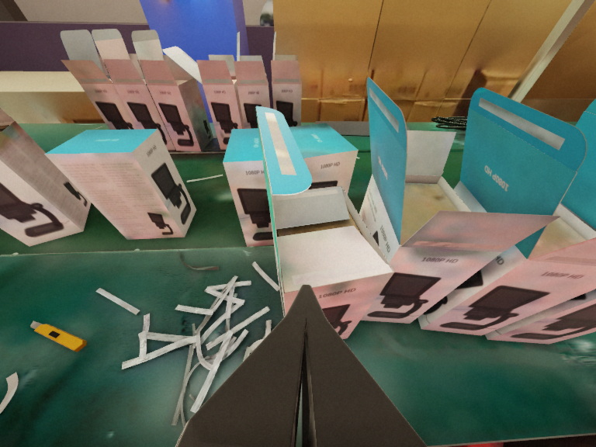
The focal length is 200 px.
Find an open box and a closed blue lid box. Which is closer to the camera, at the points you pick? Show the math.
Open box: at (326, 238), depth: about 21.8 cm
Closed blue lid box: at (124, 184), depth: about 39.4 cm
Depths: 21.8 < 39.4
Answer: open box
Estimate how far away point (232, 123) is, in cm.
77.9
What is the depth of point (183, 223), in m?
0.515
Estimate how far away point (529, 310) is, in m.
0.276
